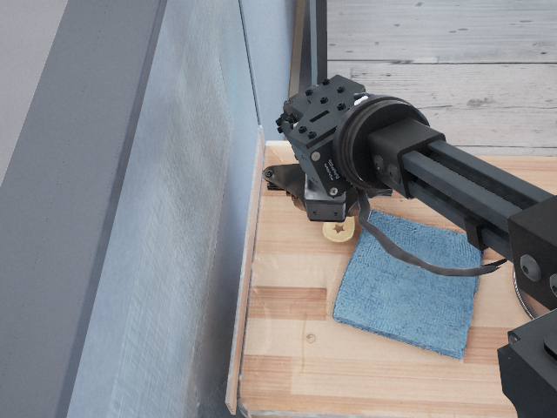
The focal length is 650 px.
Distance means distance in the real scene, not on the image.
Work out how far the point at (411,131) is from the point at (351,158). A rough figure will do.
Looks like 3 centimetres.
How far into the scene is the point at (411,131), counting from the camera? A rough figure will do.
I'd say 30 centimetres.
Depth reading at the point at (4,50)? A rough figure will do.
149 centimetres from the camera.
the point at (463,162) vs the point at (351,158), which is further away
The point at (351,158) is more distant.
